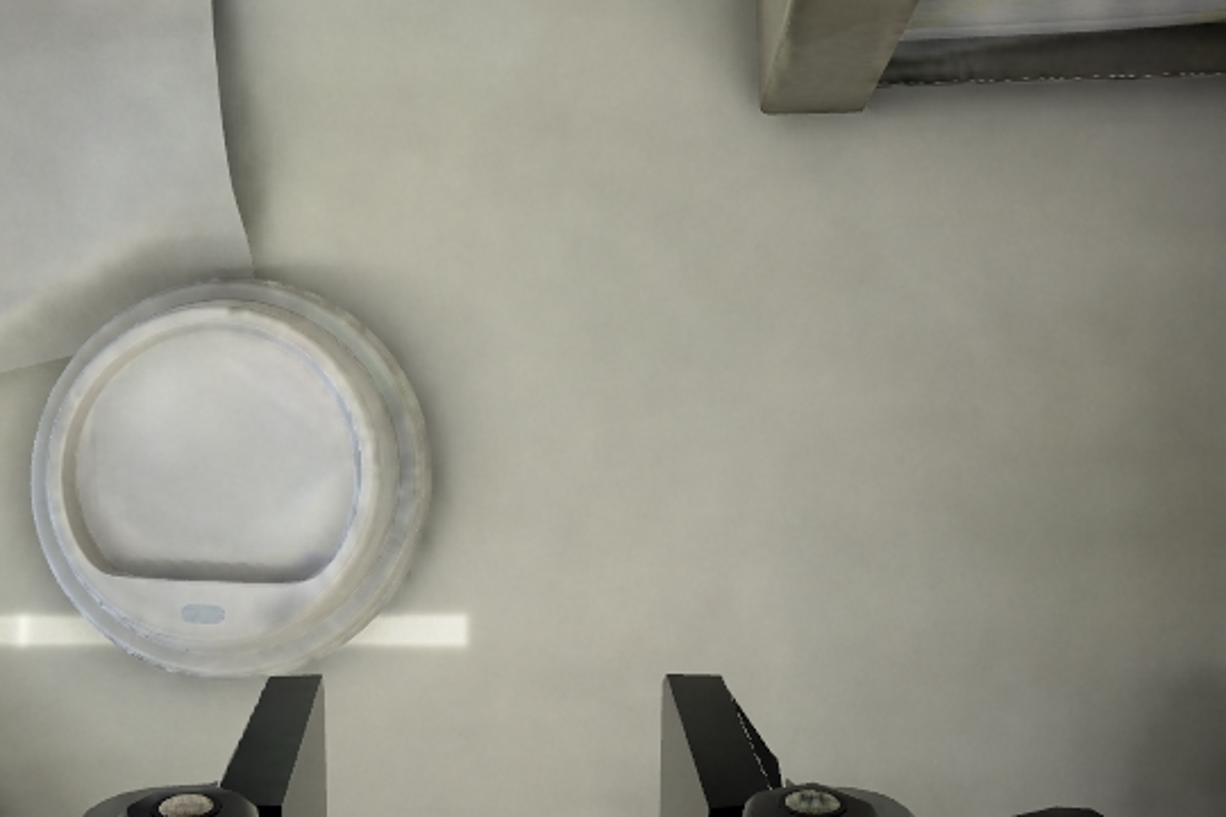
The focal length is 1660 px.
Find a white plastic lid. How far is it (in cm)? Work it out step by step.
Location: (153, 473)
Endpoints: (231, 276), (231, 680)
Size in the image = 680 - 276 = 404 px
Actual size: about 9.0 cm
Depth = focal length * actual size / size in the image = 1660 * 9.0 / 404 = 37.0 cm
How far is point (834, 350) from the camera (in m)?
0.372
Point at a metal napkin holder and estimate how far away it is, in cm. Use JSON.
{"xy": [816, 53], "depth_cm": 33.8}
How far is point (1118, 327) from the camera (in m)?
0.368
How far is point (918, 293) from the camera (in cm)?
37.2
